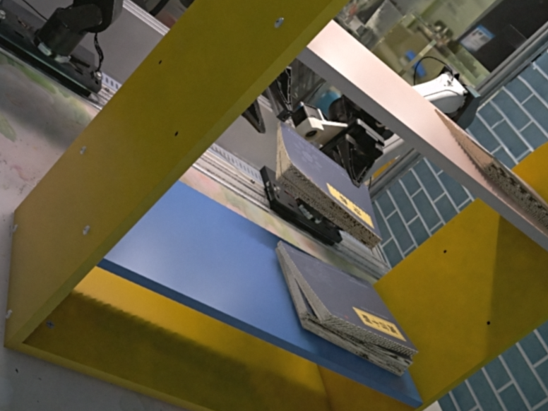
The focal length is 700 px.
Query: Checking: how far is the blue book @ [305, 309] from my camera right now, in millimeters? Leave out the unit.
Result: 813
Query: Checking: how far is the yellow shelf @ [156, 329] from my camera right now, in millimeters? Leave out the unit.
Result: 844
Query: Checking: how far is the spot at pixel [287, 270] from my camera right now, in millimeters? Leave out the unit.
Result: 869
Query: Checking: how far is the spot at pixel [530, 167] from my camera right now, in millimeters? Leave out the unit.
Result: 944
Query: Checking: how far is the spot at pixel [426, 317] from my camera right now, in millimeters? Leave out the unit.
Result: 964
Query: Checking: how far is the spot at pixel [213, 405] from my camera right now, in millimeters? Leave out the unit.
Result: 827
